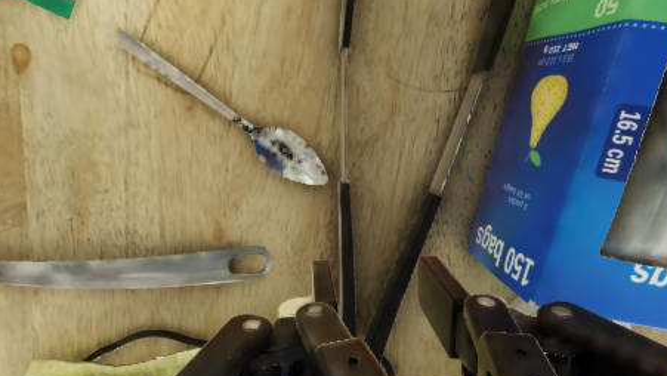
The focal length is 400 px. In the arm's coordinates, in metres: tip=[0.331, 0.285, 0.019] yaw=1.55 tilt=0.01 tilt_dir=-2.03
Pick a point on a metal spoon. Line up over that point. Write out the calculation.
Metal spoon: pixel (284, 153)
Spot straight below the gripper: (349, 226)
Offset right in the picture ≈ -0.037 m
Offset up in the picture ≈ 0.041 m
Picture right, in the arm's axes = (cos(yaw), sin(yaw)) = (cos(1.55), sin(1.55)) = (0.021, 1.000)
Picture up, in the arm's axes = (-sin(yaw), cos(yaw)) = (-1.000, 0.021)
Move = offset right × picture right + offset up × picture up = -0.037 × (0.021, 1.000) + 0.041 × (-1.000, 0.021) = (-0.042, -0.036) m
Goal = tip + move = (0.331, 0.285) + (-0.042, -0.036) = (0.289, 0.249) m
Distance to move = √((-0.042)² + (-0.036)²) = 0.055 m
Lined up already (within 0.02 m)? 0.055 ≥ 0.02, so no
